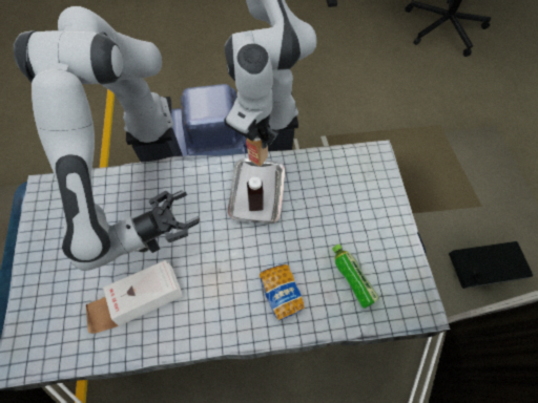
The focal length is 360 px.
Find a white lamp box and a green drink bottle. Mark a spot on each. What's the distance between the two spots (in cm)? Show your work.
White lamp box: pixel (154, 292), depth ~ 107.0 cm
Green drink bottle: pixel (364, 284), depth ~ 111.0 cm
Offset in the image plane ~ 63.2 cm
Depth offset = 111.0 - 107.0 = 4.0 cm
Total distance = sqrt(offset in the image plane**2 + depth offset**2) = sqrt(63.2**2 + 4.0**2) = 63.3 cm
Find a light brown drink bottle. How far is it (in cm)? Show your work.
Pixel: (260, 156)
Opposite edges: (247, 152), (267, 152)
Apparent size = 267 - 247 = 20 px
True size ~ 6.4 cm
Distance from the camera = focal length * true size / apparent size = 360 * 6.4 / 20 = 115.2 cm
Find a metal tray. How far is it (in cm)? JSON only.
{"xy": [280, 172], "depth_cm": 134.1}
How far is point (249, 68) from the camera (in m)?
0.776
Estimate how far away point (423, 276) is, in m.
1.188
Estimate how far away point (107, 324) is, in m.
1.103
